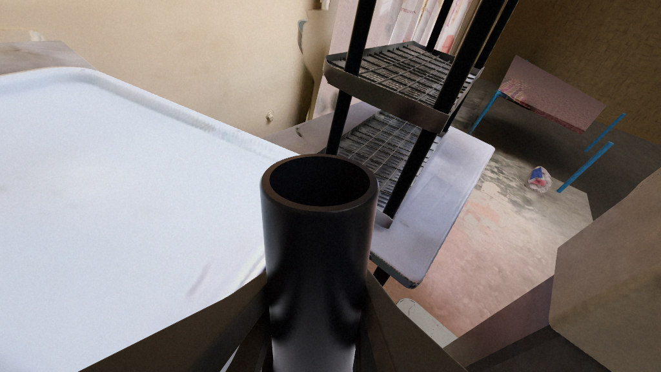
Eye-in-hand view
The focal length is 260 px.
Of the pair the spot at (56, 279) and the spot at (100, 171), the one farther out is the spot at (100, 171).
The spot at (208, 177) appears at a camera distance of 9.3 inches.
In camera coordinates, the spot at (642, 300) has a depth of 8.8 inches.
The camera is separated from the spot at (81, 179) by 8.0 inches.
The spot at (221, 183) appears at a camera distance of 9.2 inches.
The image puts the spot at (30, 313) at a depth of 5.3 inches.
